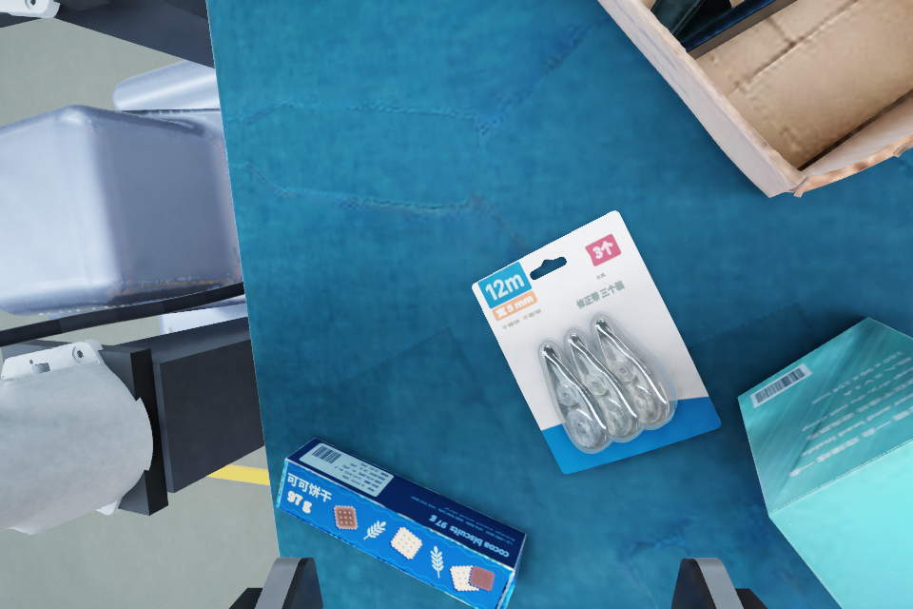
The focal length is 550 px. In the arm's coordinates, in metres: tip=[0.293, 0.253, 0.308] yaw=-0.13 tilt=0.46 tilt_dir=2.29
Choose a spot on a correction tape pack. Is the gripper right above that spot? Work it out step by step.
Correction tape pack: at (565, 357)
Spot straight below the gripper: (631, 331)
Offset right in the picture: about -0.044 m
Offset up in the picture: about -0.020 m
Picture right, in the arm's axes = (cos(yaw), sin(yaw)) = (cos(-0.13), sin(-0.13)) = (0.992, -0.130)
Picture up, in the arm's axes = (-sin(yaw), cos(yaw)) = (0.130, 0.992)
Move = offset right * picture right + offset up * picture up = -0.044 * (0.992, -0.130) + (-0.020) * (0.130, 0.992) = (-0.046, -0.014) m
Goal = tip + move = (0.293, 0.253) + (-0.046, -0.014) = (0.247, 0.239) m
Distance to move = sqrt((-0.046)^2 + (-0.014)^2) = 0.048 m
Lined up (within 0.02 m)? 0.048 >= 0.02, so no
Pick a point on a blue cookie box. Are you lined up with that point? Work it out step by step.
Blue cookie box: at (454, 551)
Spot straight below the gripper: (631, 331)
Offset right in the picture: about -0.117 m
Offset up in the picture: about -0.169 m
Picture right, in the arm's axes = (cos(yaw), sin(yaw)) = (cos(-0.13), sin(-0.13)) = (0.992, -0.130)
Picture up, in the arm's axes = (-sin(yaw), cos(yaw)) = (0.130, 0.992)
Move = offset right * picture right + offset up * picture up = -0.117 * (0.992, -0.130) + (-0.169) * (0.130, 0.992) = (-0.138, -0.152) m
Goal = tip + move = (0.293, 0.253) + (-0.138, -0.152) = (0.155, 0.101) m
Distance to move = sqrt((-0.138)^2 + (-0.152)^2) = 0.205 m
Lined up (within 0.02 m)? 0.205 >= 0.02, so no
